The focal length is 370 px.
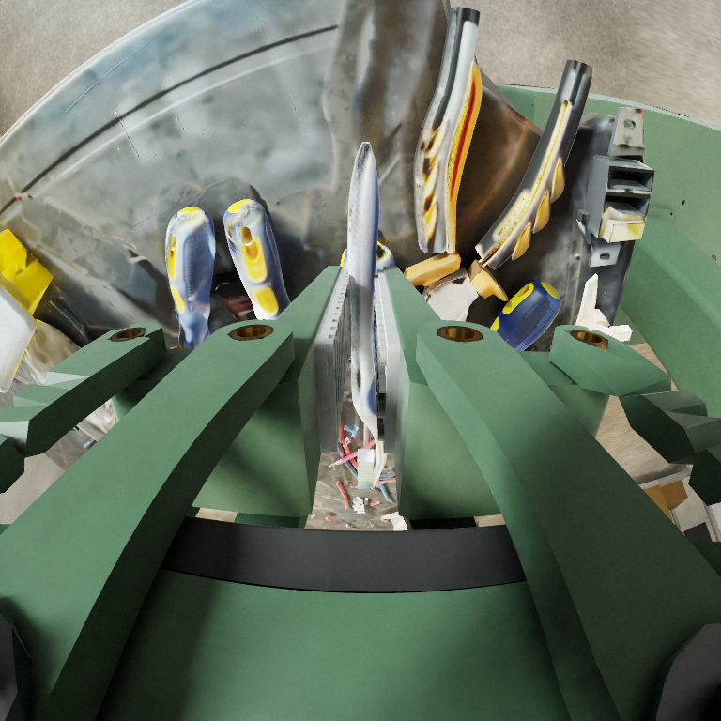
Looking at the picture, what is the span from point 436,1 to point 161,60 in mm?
123

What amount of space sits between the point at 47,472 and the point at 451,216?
1.317m

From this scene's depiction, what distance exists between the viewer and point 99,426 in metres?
0.272

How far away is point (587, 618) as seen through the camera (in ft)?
0.038

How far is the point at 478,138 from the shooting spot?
0.143 m

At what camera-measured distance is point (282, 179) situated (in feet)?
0.522

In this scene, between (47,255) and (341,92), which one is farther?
(47,255)

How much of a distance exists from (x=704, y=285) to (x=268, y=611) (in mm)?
580

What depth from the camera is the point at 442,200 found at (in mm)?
151

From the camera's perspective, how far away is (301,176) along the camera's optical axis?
0.520 ft

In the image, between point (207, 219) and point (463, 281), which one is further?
point (463, 281)

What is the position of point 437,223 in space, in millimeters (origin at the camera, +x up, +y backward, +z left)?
(63, -159, -36)

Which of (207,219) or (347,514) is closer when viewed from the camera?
(207,219)

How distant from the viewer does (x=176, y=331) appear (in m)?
0.225

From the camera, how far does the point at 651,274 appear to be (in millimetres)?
424

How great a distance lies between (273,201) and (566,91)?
0.491 ft

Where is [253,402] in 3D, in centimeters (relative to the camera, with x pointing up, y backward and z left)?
(-0.4, -3.5, 1.1)

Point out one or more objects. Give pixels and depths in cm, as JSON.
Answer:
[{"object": "black switch module", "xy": [608, 178], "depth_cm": 13.4}, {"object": "screwdriver", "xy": [193, 296], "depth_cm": 17.7}]
